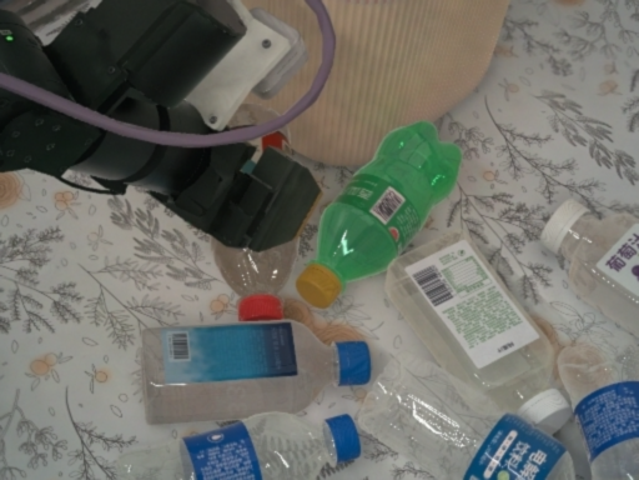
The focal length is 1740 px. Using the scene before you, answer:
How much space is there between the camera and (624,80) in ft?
4.50

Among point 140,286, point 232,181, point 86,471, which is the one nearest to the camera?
point 232,181

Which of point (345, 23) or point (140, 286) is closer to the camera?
point (345, 23)

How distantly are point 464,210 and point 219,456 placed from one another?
30.2 centimetres

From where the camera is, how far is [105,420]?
1.17 meters

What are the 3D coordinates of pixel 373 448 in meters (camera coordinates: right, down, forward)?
(0.037, 0.140, 1.175)

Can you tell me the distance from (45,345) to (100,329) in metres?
0.04

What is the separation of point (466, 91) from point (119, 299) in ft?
1.05

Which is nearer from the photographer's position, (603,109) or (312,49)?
(312,49)

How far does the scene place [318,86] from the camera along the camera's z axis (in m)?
0.90

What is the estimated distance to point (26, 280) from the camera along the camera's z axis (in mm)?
1233

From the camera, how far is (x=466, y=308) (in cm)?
119.6

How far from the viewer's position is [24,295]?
4.021 feet

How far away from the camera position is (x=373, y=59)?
1.19 metres

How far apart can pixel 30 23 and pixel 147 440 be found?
1.301 ft

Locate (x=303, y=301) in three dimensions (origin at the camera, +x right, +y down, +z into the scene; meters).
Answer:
(-0.011, 0.044, 1.237)

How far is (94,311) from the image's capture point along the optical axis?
1.22 m
